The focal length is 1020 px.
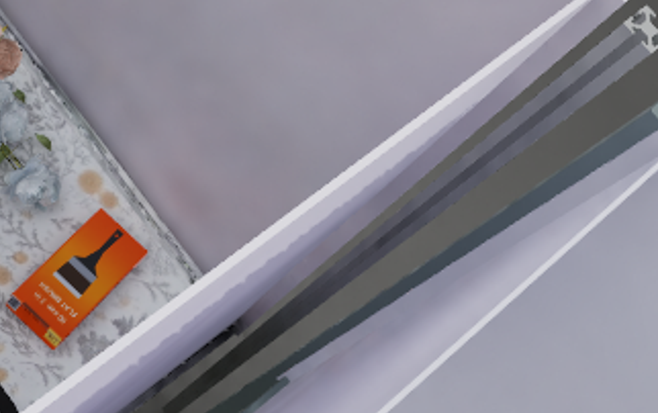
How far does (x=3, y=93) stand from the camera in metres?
1.47

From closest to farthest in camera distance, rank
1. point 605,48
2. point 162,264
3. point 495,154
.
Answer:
point 605,48, point 495,154, point 162,264

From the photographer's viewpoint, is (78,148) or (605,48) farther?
(78,148)

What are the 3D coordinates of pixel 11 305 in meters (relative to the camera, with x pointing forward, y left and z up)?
(1.421, 0.454, -0.143)

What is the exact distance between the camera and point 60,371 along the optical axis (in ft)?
4.68

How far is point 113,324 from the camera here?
4.850 ft

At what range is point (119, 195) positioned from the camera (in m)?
1.55

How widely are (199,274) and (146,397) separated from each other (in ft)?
0.66

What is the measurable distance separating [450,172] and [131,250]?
2.072 ft

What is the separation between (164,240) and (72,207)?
0.15 metres

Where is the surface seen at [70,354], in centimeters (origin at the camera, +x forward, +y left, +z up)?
(144.0, 37.1, -21.4)

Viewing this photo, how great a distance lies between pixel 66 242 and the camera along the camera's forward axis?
1.47 metres

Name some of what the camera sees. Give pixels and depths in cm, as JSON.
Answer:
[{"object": "orange box", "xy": [86, 270], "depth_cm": 146.3}, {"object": "blue peony stem", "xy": [19, 180], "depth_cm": 143.1}]

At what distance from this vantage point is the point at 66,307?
1.43 metres

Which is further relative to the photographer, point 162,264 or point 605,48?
point 162,264

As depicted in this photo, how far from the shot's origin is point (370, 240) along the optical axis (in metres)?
1.21

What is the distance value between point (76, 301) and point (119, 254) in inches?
3.81

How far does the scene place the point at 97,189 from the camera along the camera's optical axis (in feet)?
5.05
